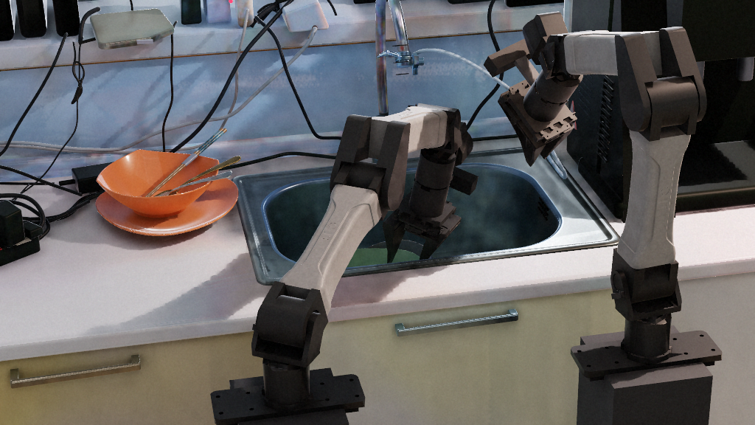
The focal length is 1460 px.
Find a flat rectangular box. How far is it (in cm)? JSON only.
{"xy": [145, 21], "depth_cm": 255.9}
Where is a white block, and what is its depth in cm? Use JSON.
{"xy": [304, 14], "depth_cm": 253.4}
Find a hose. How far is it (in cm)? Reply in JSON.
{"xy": [429, 49], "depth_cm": 238.7}
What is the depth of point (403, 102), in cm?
268.8
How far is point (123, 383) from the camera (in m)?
2.158
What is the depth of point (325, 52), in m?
2.620
